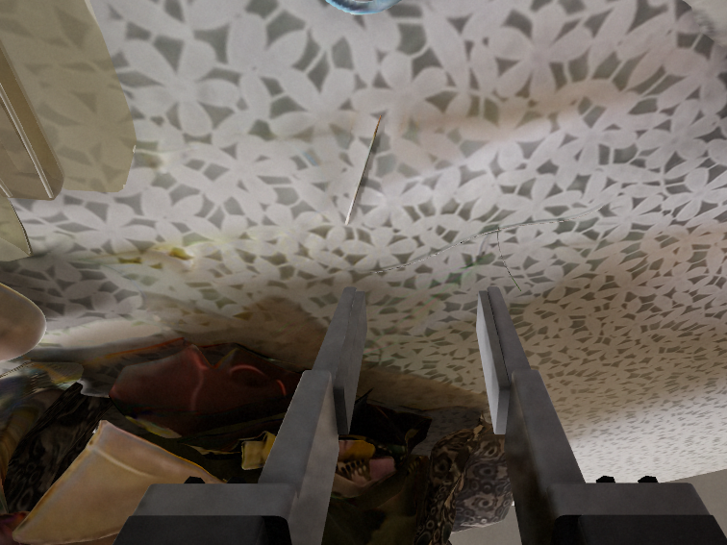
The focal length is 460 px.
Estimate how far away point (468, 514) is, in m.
0.42
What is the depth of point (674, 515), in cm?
7.9
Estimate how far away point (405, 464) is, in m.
0.32
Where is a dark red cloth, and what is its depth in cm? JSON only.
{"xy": [151, 389], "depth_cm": 24.6}
